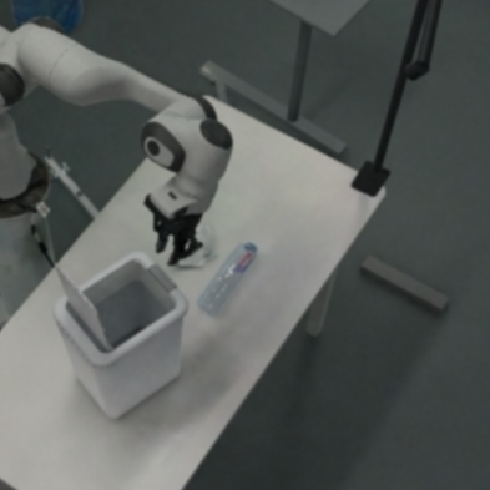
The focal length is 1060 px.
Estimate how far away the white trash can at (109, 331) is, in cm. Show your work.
Physical span ≈ 28.9 cm
Edges: (66, 348), (188, 301)
Span in pixels = √((188 - 66)² + (348 - 301)²) = 131 px
Distance from the camera = focal length · physical span / span in pixels = 1060 · 28.9 / 131 = 233.8 cm
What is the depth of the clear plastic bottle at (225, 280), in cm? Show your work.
Physical span ≈ 20.6 cm
Edges: (203, 312), (250, 246)
Span in pixels = √((250 - 203)² + (312 - 246)²) = 81 px
Distance from the camera = focal length · physical span / span in pixels = 1060 · 20.6 / 81 = 269.6 cm
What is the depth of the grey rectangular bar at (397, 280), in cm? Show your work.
Physical span ≈ 29.9 cm
Edges: (363, 262), (445, 306)
Span in pixels = √((445 - 363)² + (306 - 262)²) = 93 px
Distance from the camera = focal length · physical span / span in pixels = 1060 · 29.9 / 93 = 340.8 cm
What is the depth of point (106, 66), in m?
2.090
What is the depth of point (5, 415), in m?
2.477
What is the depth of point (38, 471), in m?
2.407
